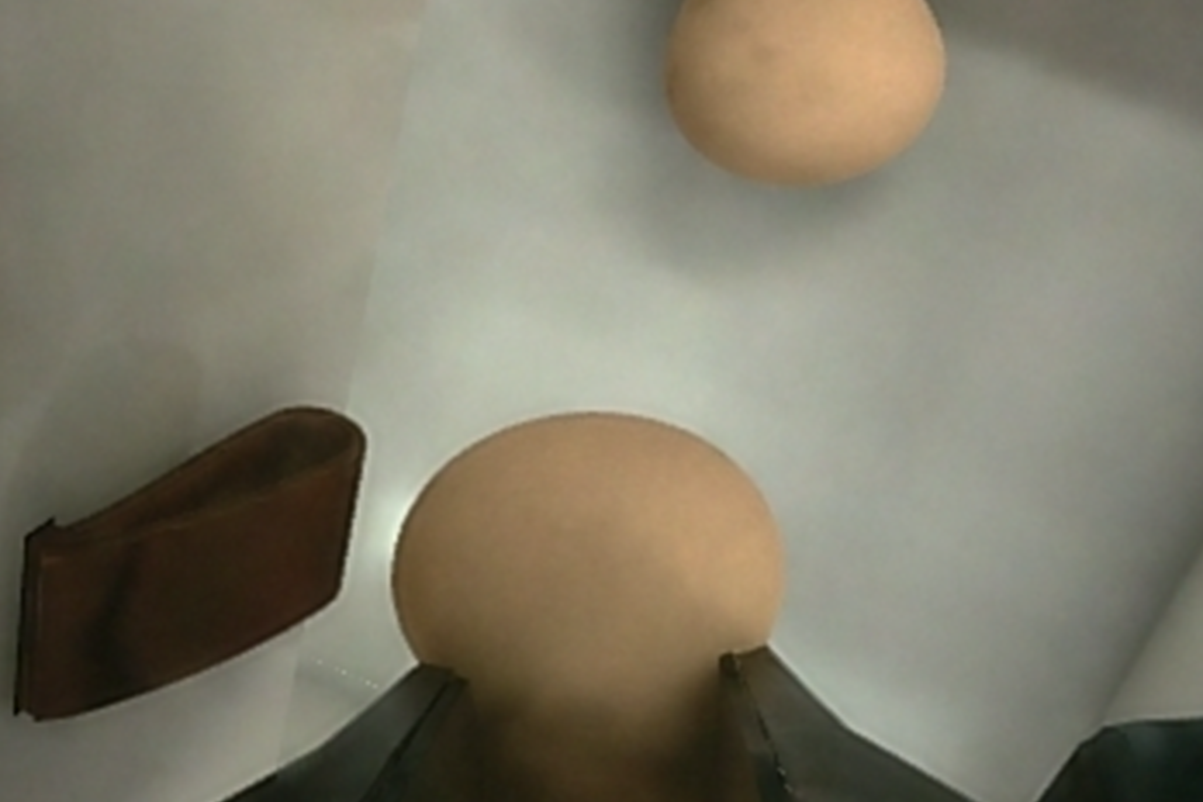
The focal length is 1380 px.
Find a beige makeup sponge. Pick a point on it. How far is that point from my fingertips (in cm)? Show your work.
Where the fingertips would meet: pixel (592, 621), depth ≈ 13.8 cm
Beige makeup sponge: pixel (592, 703), depth ≈ 12.4 cm
Ahead = object depth - fingertip depth = 12.4 - 13.8 = -1.4 cm
Right of the fingertips ≈ 0.1 cm
Down from the fingertips ≈ 0.5 cm
Total distance = √(ahead² + right² + down²) = √((-1.4)² + 0.1² + 0.5²) = 1.5 cm
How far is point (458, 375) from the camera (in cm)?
25.1
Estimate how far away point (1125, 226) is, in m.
0.210
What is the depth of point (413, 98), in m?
0.231
